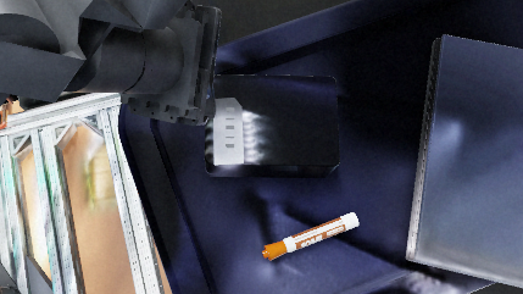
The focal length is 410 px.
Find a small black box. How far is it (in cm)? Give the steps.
Position in the image: (254, 118)
Edge pixels: (272, 75), (272, 178)
Span in the image = 178 - 75 = 103 px
True span: about 12.2 cm
Depth = focal length * true span / span in the image = 410 * 12.2 / 103 = 48.6 cm
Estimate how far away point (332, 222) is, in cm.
49.0
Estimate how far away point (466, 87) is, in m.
0.513
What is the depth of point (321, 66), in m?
0.553
